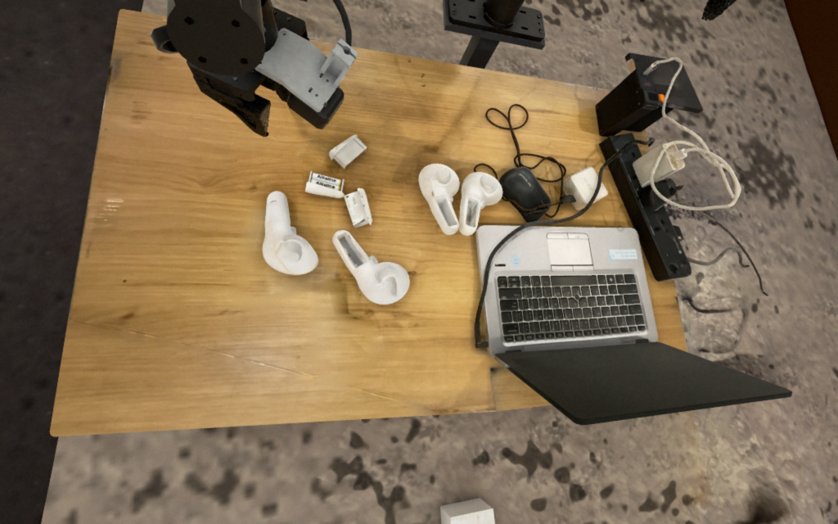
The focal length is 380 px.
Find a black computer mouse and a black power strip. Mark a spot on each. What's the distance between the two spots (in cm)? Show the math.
Black computer mouse: at (525, 181), depth ≈ 64.1 cm
Black power strip: at (659, 227), depth ≈ 69.5 cm
Gap in the image plane ≈ 26.8 cm
Depth gap = 69.5 - 64.1 = 5.4 cm
Straight-line distance = √(gap in the image plane² + depth gap²) = √(26.8² + 5.4²) = 27.3 cm
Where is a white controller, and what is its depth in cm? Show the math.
Position in the image: (383, 280)
Opposite edges: (338, 253), (404, 295)
Size in pixels = √((404 - 338)² + (295 - 253)²) = 78 px
Physical size ≈ 10.9 cm
Distance from the camera = focal length × physical size / size in pixels = 380 × 10.9 / 78 = 53.1 cm
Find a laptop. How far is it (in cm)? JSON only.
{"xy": [547, 277], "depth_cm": 62.9}
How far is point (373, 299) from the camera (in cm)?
53.2
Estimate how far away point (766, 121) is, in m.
1.238
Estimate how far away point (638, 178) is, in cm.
70.9
